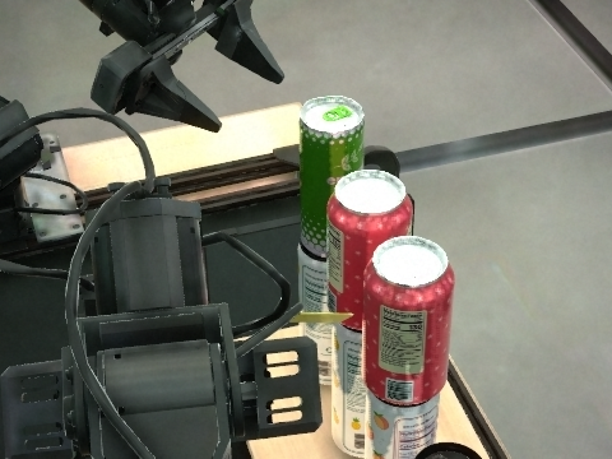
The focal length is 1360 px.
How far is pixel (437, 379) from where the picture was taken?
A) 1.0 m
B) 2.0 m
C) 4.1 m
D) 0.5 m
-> A) 1.0 m
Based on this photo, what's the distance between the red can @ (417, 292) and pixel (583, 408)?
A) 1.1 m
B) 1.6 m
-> B) 1.6 m
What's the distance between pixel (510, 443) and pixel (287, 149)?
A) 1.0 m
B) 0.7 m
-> A) 1.0 m
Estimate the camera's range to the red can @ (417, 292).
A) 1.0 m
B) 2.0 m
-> A) 1.0 m
